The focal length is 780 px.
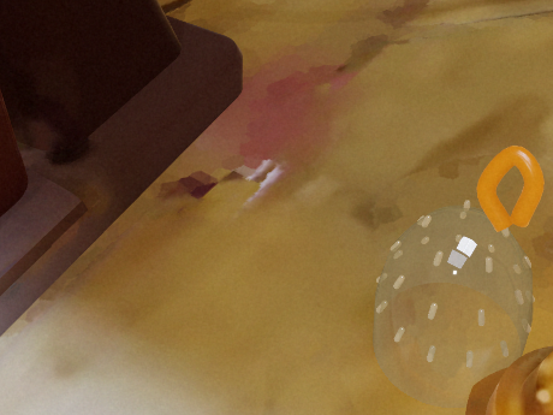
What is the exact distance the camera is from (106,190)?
284 mm

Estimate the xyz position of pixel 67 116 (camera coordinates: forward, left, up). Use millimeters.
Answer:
(291, 76, 34)

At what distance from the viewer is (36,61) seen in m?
0.279

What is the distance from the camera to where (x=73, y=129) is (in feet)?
0.960

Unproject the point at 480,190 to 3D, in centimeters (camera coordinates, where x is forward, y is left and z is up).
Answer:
(20.6, -5.5, 0.5)

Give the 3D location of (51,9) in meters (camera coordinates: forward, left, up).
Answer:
(0.272, 0.077, 0.068)

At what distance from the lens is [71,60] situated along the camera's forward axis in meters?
0.289

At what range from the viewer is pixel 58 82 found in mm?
287

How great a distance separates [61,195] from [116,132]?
0.035 m

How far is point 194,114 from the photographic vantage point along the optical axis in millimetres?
316

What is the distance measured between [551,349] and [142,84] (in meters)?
0.189

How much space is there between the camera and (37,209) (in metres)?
0.272

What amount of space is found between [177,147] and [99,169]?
0.040 metres

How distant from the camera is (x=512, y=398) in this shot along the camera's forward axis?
0.196 metres

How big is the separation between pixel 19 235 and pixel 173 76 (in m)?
0.093

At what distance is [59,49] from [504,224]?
0.169m

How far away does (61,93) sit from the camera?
288mm
